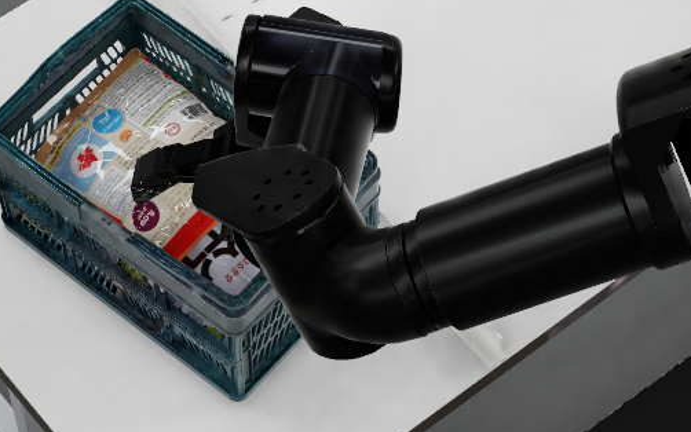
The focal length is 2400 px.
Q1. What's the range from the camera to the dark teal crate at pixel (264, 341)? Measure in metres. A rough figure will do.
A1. I'd say 2.1 metres.

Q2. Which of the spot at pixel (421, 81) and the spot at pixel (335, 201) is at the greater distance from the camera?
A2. The more distant is the spot at pixel (421, 81).

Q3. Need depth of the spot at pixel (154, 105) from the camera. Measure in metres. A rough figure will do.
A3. About 2.2 metres.

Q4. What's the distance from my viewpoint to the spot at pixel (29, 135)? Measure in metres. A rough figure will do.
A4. About 2.2 metres.

